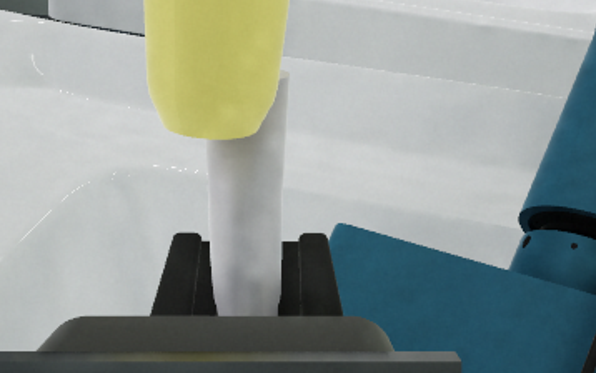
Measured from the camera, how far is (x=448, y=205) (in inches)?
16.06

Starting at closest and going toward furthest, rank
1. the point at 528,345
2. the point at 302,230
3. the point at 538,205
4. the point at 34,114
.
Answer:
the point at 528,345 → the point at 538,205 → the point at 302,230 → the point at 34,114

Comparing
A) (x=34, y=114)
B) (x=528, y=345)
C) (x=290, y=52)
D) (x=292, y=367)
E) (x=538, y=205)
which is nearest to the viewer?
(x=292, y=367)

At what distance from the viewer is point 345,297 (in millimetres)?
283

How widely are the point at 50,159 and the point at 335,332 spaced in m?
0.364

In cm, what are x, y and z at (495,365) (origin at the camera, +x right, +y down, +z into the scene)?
(5.0, 4.5, 25.5)

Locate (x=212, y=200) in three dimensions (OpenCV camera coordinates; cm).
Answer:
(-1.0, 0.2, 12.0)

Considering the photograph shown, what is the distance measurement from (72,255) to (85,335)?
335 mm

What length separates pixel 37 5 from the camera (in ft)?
6.552

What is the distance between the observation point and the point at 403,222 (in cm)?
40.6

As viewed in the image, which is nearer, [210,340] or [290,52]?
[210,340]

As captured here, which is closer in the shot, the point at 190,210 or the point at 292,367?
the point at 292,367

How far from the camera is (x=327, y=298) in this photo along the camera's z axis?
13.3 cm

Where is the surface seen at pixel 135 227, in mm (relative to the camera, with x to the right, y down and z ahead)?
(-68, 17, 424)

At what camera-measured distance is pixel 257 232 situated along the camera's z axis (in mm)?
119

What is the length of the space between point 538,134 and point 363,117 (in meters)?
0.075

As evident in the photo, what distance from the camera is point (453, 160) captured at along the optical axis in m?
0.434

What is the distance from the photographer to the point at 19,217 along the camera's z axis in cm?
37.1

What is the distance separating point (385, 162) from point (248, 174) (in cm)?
31.8

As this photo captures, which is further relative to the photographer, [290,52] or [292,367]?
[290,52]

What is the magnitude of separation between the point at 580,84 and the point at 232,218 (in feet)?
0.643

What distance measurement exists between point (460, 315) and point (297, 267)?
0.441ft

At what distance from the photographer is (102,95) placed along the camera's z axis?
46.4cm
